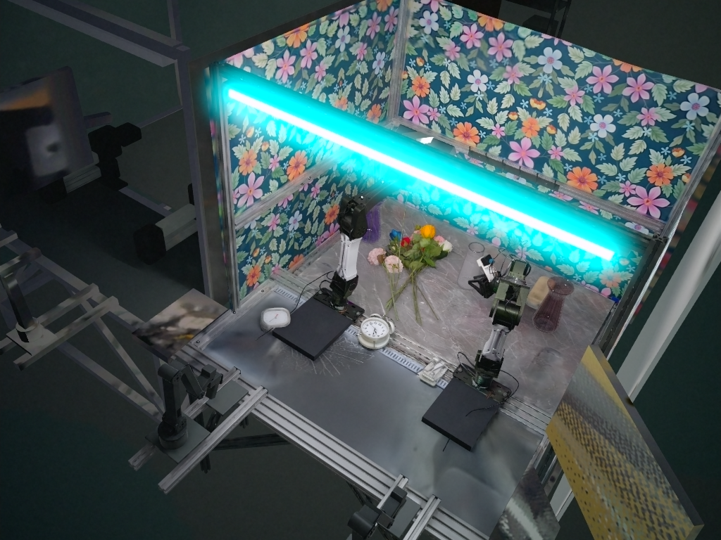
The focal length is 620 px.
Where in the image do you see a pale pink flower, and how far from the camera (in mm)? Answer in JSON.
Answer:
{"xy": [389, 264], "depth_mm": 2564}

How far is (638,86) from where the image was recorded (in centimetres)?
209.2

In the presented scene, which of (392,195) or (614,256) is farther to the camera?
(392,195)

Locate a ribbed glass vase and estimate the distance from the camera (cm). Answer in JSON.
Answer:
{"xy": [557, 288], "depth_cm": 231.6}

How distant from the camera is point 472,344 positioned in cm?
230.7

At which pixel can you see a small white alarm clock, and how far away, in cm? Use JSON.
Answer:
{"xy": [271, 318], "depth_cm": 227.7}

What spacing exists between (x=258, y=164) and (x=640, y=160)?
1.355m

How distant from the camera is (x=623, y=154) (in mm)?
2246

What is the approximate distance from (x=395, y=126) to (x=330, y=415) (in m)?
1.339

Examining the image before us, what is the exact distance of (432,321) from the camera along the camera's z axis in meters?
2.380

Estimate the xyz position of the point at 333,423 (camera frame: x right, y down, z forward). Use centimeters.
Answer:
(-8.8, 49.8, 200.7)

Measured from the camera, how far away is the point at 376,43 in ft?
7.877

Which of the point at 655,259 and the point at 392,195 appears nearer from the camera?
the point at 655,259

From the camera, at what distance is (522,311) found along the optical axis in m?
1.847

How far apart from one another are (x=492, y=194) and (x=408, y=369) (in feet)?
3.200

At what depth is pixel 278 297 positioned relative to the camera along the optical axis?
2413 mm

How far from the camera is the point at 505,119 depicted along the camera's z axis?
244.1 cm

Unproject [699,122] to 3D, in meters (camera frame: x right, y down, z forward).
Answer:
(1.120, -0.487, 2.048)

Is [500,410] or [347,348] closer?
[500,410]

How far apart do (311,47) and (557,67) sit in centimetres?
87.5
